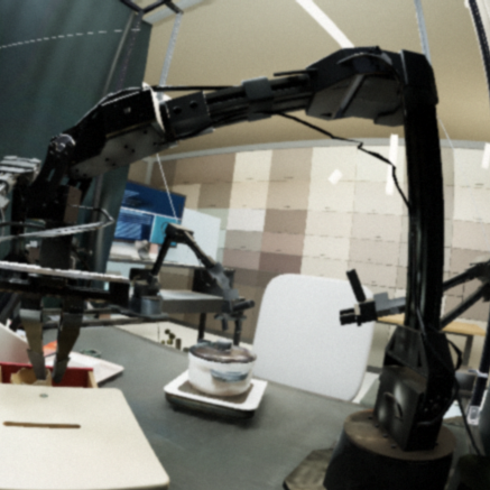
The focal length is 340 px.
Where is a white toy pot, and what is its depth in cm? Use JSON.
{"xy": [216, 381], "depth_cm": 50.6}
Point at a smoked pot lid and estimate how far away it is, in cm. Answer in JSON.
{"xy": [219, 354], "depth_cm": 52.0}
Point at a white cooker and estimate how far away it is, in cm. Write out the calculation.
Location: (178, 387)
Edge pixels: (163, 388), (260, 401)
Span in the image = √((260 − 163)² + (401 − 388)²) = 98 px
Real span ≈ 15.5 cm
Distance = focal length × real span ÷ span in the image = 340 × 15.5 ÷ 98 = 53.8 cm
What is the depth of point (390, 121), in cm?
31.7
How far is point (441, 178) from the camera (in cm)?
26.4
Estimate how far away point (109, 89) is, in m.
1.154
